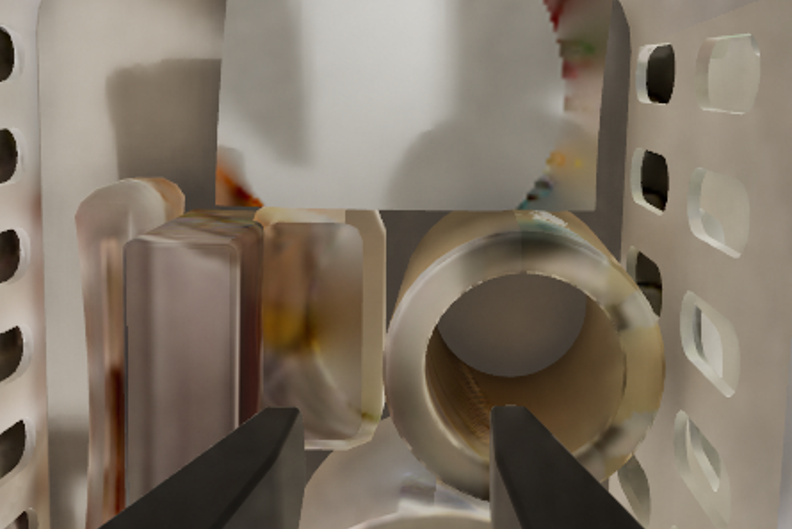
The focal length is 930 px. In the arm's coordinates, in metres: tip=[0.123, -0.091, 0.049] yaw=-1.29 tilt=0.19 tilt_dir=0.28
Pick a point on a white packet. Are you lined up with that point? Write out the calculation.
White packet: pixel (442, 59)
Spot straight below the gripper: (407, 391)
Gap right in the image ≈ 0.004 m
Gap up in the image ≈ 0.047 m
Image right, in the arm's axes = (cos(yaw), sin(yaw)) = (cos(-1.29), sin(-1.29)) = (0.277, -0.961)
Image up, in the arm's axes = (-sin(yaw), cos(yaw)) = (0.961, 0.277)
Move = gap right × image right + gap up × image up = 0.004 × (0.277, -0.961) + 0.047 × (0.961, 0.277) = (0.046, 0.009) m
Target = tip + move = (0.123, -0.091) + (0.046, 0.009) = (0.169, -0.082) m
Length of the move = √(0.046² + 0.009²) = 0.047 m
Lined up (within 0.02 m)? 0.047 ≥ 0.02, so no
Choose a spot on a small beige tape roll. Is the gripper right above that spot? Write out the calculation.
Small beige tape roll: pixel (623, 366)
Spot straight below the gripper: (407, 391)
Gap right in the image ≈ 0.030 m
Gap up in the image ≈ 0.004 m
Image right, in the arm's axes = (cos(yaw), sin(yaw)) = (cos(-1.29), sin(-1.29)) = (0.277, -0.961)
Image up, in the arm's axes = (-sin(yaw), cos(yaw)) = (0.961, 0.277)
Move = gap right × image right + gap up × image up = 0.030 × (0.277, -0.961) + 0.004 × (0.961, 0.277) = (0.012, -0.028) m
Target = tip + move = (0.123, -0.091) + (0.012, -0.028) = (0.135, -0.119) m
Length of the move = √(0.012² + (-0.028)²) = 0.030 m
Lined up (within 0.02 m)? 0.030 ≥ 0.02, so no
